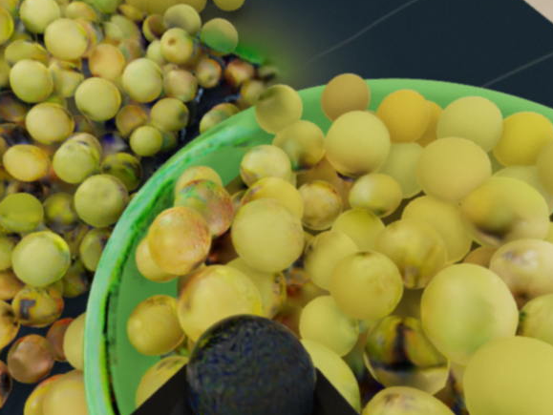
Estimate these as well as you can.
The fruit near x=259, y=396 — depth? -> I'd estimate 83 millimeters.
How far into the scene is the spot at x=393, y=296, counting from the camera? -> About 161 millimeters.
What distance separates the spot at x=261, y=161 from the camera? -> Roughly 226 millimeters from the viewpoint.
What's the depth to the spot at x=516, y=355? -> I'd say 123 millimeters.
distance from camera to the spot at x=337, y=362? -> Its depth is about 153 millimeters.
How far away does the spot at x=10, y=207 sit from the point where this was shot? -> That's 245 millimeters.
